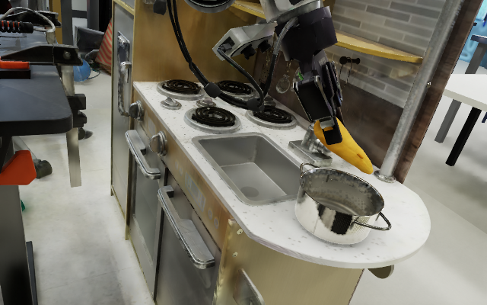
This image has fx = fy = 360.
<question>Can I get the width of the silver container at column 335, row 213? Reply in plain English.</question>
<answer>Something like 13.0 centimeters.</answer>
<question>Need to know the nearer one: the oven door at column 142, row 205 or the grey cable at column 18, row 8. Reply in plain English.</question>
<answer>the grey cable</answer>
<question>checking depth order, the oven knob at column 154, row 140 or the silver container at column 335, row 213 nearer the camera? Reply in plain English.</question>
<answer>the silver container</answer>
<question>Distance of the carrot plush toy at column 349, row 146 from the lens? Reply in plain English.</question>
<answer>Looks like 50.5 centimeters.</answer>
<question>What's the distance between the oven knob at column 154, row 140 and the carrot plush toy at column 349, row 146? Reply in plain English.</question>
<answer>They're about 46.5 centimeters apart.</answer>
